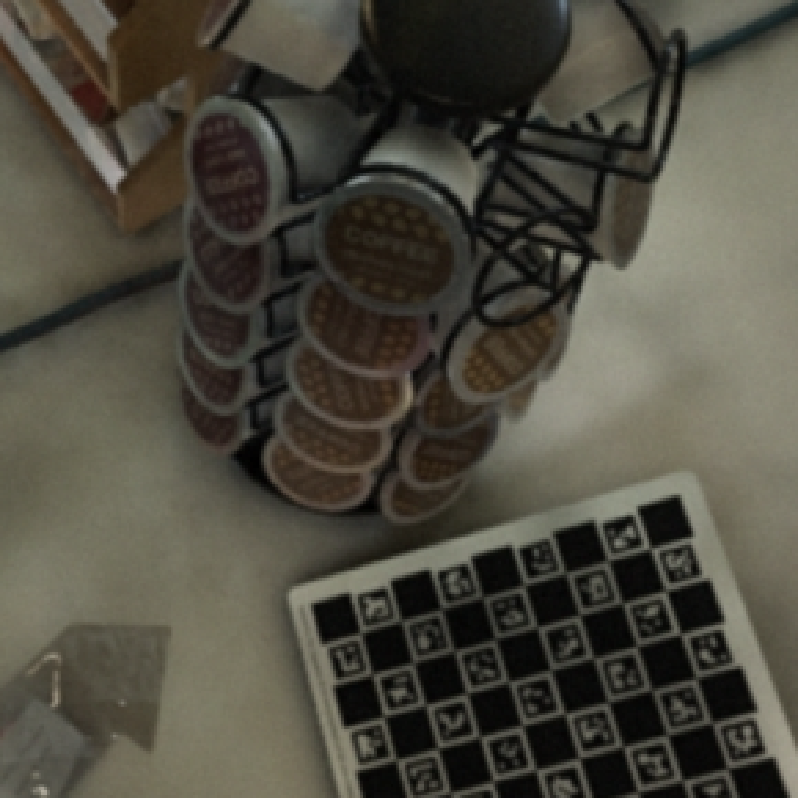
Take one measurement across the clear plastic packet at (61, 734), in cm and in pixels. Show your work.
Physical size: about 5.5 cm
Endpoints: (10, 680), (92, 767)
Size in the image = sqrt((92 - 10)^2 + (767 - 680)^2) = 120 px
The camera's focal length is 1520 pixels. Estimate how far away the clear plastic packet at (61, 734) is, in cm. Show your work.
Distance from the camera = focal length * physical size / size in the image = 1520 * 5.5 / 120 = 69.7 cm
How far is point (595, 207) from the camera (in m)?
0.513
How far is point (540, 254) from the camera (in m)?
0.669
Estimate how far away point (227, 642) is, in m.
0.731
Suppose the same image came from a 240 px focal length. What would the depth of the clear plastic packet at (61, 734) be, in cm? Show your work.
Distance from the camera = focal length * physical size / size in the image = 240 * 5.5 / 120 = 11.0 cm
